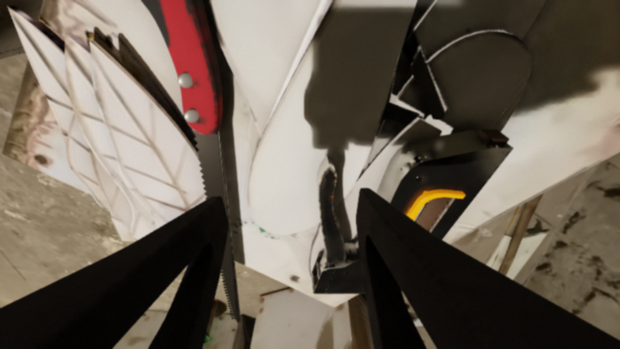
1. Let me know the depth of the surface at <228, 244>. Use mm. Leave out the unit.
206
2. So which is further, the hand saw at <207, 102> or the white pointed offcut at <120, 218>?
white pointed offcut
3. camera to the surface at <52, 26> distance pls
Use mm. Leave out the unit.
129
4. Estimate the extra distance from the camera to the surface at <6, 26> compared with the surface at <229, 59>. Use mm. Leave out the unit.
164
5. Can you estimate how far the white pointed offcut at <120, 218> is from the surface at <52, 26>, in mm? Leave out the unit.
127
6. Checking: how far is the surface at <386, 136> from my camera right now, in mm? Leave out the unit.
160
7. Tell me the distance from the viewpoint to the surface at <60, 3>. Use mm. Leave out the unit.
124
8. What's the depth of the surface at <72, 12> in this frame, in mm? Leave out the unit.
126
